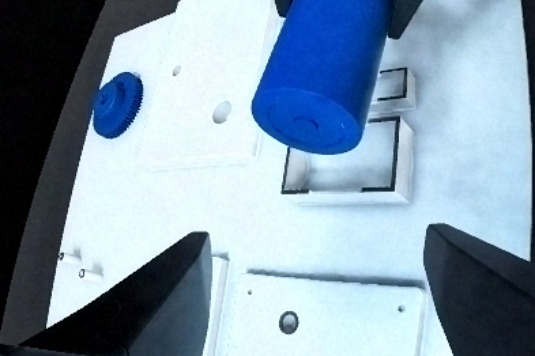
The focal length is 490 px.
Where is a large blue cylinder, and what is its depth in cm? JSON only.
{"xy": [336, 25], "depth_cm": 13.3}
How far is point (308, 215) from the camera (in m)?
0.274
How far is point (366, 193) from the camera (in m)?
0.237
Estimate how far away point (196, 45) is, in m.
0.359
